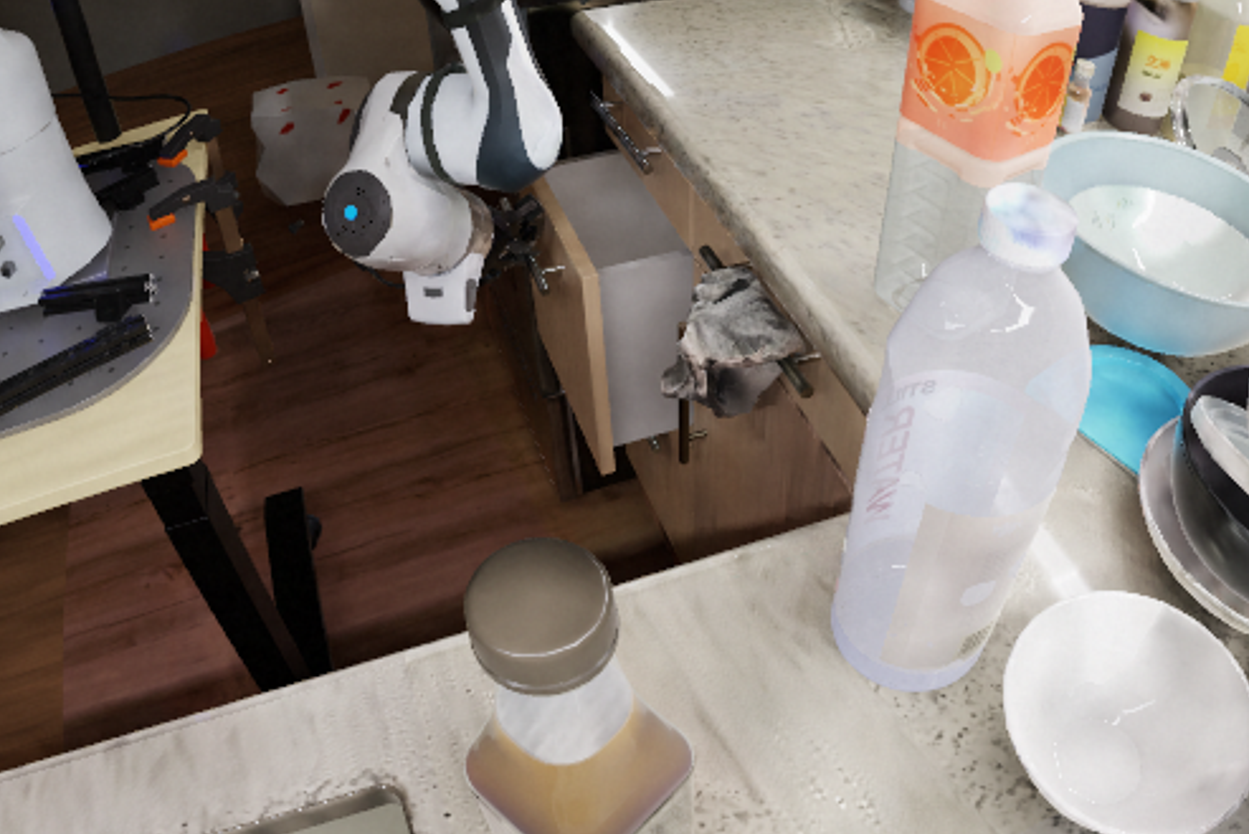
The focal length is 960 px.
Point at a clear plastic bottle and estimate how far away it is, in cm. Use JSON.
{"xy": [915, 505], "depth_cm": 36.3}
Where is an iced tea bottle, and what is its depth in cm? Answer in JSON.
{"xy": [581, 769], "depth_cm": 27.0}
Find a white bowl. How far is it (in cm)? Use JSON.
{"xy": [1179, 708], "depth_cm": 43.1}
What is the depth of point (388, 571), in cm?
155.7
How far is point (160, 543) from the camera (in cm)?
157.9
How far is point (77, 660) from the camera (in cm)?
141.3
